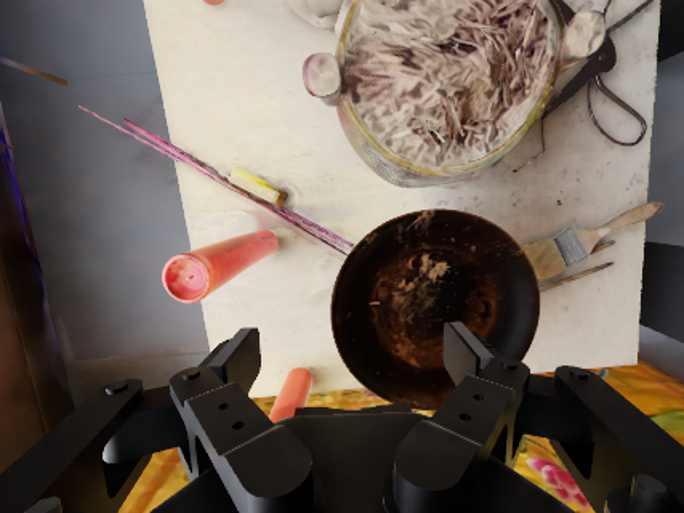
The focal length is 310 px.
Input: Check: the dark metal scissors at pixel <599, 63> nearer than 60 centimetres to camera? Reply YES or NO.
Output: YES
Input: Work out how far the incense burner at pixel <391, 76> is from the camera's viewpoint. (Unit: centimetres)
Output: 23.0 centimetres
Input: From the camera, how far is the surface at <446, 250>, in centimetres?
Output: 28.3 centimetres
